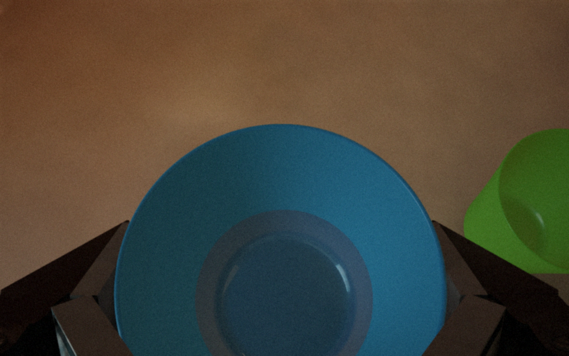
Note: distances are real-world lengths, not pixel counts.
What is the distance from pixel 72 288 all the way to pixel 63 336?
1.5 centimetres

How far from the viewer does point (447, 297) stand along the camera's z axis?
0.111m

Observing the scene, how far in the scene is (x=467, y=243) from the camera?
4.93 inches

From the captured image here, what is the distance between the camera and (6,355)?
87 mm

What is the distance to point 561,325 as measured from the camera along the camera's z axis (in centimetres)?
9.4

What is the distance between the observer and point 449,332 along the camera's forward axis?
0.298ft

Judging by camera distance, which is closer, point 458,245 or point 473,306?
point 473,306

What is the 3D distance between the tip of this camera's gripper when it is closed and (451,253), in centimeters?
5.4

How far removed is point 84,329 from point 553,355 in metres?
0.088

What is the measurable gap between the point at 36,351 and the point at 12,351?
0.046 ft

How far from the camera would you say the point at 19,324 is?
0.308 feet

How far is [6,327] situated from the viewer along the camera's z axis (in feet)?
0.305

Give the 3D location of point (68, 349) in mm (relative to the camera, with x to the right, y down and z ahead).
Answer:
(-42, 33, 91)

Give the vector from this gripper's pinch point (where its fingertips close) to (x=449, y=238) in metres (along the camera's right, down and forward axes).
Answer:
(0.046, -0.005, -0.023)

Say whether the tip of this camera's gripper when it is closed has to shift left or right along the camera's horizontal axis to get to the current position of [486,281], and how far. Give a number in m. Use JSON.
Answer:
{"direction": "right", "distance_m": 0.048}

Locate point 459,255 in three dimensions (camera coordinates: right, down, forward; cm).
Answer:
(4.4, 1.9, 11.8)

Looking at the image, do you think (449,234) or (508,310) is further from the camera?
(449,234)

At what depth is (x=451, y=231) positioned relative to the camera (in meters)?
0.132

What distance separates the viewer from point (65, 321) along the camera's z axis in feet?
0.308

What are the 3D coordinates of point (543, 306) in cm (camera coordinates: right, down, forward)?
(5.5, 2.7, 10.0)

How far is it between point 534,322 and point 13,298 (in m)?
0.109
